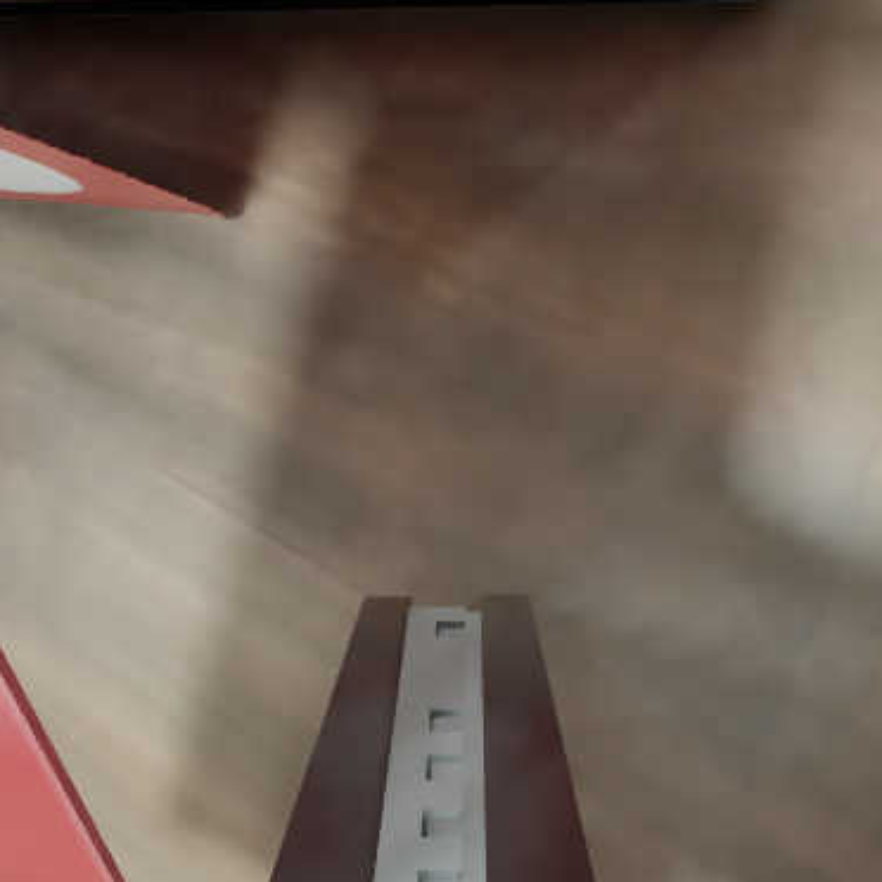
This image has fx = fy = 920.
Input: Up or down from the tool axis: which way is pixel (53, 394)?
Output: Down.
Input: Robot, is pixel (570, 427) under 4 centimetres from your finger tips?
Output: No.
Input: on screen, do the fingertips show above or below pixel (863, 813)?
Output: Above.
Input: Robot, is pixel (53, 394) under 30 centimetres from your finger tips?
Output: Yes.
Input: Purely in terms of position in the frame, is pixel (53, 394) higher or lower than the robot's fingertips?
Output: Higher.
